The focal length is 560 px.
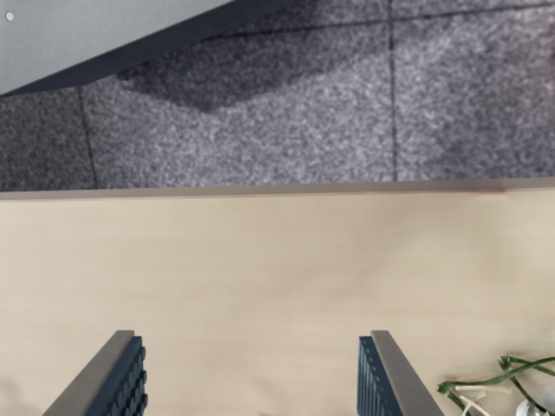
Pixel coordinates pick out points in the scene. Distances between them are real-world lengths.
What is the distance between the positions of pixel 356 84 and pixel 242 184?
0.929 ft

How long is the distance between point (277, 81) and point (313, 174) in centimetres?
18.0

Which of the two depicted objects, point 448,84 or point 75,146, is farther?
point 75,146

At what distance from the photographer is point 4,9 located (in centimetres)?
75.5

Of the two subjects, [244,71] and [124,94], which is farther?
[124,94]

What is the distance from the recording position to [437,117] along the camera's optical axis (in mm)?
948

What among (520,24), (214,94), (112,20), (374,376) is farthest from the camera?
(214,94)

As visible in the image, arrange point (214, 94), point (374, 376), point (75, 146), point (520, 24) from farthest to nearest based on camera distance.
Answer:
point (75, 146) → point (214, 94) → point (520, 24) → point (374, 376)

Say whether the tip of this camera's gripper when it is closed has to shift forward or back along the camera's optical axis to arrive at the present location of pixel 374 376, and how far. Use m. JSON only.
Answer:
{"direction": "back", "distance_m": 0.024}

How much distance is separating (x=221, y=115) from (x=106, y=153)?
0.260 meters

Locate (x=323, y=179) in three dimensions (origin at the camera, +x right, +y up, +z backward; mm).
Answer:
(85, 52, -1027)

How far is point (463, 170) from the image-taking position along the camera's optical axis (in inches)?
37.91

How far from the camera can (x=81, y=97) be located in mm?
1097

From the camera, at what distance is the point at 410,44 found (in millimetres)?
925

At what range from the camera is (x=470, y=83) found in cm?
92.0

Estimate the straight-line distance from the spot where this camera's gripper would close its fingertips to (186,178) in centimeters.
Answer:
97.7

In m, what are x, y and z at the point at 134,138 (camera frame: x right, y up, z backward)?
(-0.279, 0.136, -1.095)

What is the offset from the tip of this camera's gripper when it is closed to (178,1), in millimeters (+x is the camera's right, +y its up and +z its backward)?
(-117, 296, -559)

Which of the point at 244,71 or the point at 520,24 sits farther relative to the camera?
the point at 244,71

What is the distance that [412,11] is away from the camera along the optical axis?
0.910m

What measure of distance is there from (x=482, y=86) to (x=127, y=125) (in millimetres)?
653

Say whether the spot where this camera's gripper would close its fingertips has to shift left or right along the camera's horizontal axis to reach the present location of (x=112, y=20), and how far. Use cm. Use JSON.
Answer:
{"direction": "left", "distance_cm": 20.7}

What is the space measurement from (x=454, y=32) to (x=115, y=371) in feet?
2.980

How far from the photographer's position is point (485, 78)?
2.995 ft

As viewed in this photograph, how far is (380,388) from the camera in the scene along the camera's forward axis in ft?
0.357

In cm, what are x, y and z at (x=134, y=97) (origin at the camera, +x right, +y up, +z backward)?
(-27.2, 21.1, -107.0)

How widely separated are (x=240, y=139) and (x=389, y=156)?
0.275 m
